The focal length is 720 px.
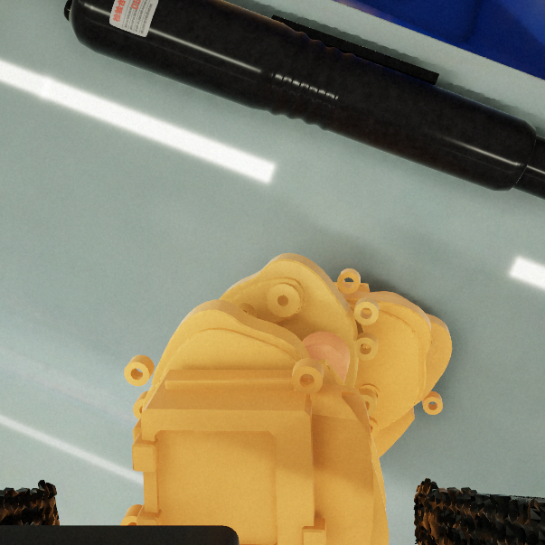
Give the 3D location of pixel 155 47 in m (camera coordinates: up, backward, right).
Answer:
(0.088, -0.279, -0.046)

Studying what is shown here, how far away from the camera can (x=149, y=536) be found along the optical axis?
0.10 m

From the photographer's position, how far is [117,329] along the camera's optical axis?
352 millimetres

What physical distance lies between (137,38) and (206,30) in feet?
0.09

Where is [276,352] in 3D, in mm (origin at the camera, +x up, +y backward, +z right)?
(-24, -220, 1)

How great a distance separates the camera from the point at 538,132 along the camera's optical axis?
0.985ft

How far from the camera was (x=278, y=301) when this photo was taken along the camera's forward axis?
251 mm

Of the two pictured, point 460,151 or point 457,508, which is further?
point 460,151

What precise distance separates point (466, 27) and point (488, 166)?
1.014ft

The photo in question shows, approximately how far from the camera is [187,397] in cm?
20.0

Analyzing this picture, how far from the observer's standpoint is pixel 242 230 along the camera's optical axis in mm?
330

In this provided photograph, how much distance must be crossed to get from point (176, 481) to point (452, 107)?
0.562 ft

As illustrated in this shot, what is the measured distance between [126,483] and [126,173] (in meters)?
0.16

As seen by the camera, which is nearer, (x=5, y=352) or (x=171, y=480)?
(x=171, y=480)

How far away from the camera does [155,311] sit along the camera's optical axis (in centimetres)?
34.7

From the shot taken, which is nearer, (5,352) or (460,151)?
(460,151)

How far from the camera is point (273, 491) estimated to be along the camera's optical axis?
199 mm
